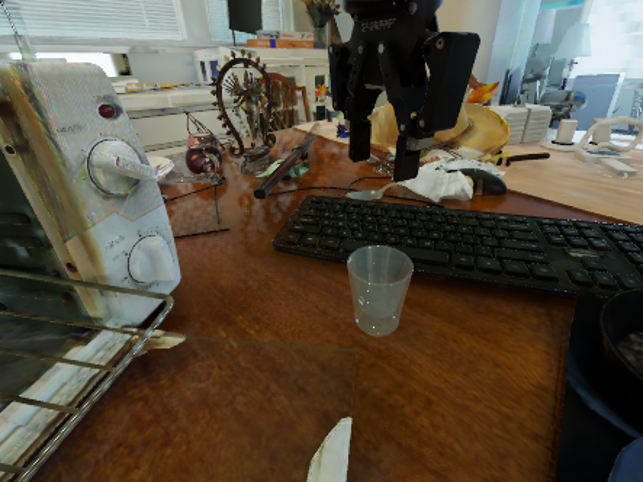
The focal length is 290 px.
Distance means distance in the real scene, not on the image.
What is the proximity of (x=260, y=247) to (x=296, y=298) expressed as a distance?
103 millimetres

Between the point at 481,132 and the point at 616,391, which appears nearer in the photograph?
the point at 616,391

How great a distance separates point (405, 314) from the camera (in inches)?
10.29

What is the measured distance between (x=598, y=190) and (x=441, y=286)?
390mm

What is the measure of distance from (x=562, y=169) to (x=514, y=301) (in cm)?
44.9

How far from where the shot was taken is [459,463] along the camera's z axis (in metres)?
0.172

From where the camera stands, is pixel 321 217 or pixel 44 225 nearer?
pixel 44 225

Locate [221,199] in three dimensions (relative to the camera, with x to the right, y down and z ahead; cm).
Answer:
(-16.5, -7.5, 49.1)

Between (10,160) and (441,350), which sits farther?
(441,350)

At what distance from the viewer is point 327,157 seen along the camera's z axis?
672 mm

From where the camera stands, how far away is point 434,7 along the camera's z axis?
16.7 cm

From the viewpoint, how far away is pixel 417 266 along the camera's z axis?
297 millimetres

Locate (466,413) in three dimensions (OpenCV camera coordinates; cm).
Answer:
(9.3, 10.6, 19.3)

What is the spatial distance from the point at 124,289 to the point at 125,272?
28 mm

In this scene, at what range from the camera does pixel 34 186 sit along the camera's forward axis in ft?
0.546

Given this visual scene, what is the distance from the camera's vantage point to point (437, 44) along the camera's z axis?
156mm

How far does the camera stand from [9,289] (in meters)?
0.224
